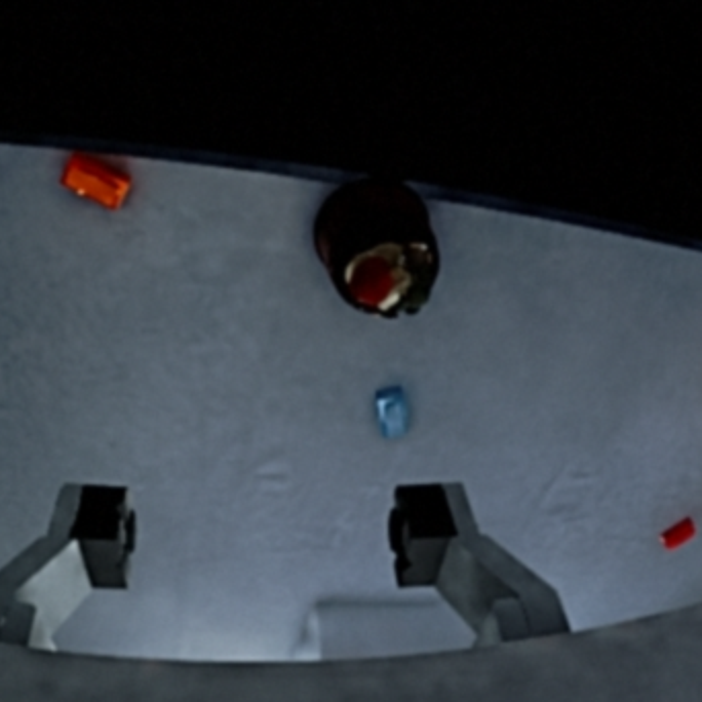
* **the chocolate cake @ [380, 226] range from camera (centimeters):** 28
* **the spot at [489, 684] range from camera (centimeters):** 9
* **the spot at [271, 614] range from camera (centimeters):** 52
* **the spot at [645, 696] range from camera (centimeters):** 9
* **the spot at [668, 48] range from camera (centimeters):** 62
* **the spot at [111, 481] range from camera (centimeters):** 41
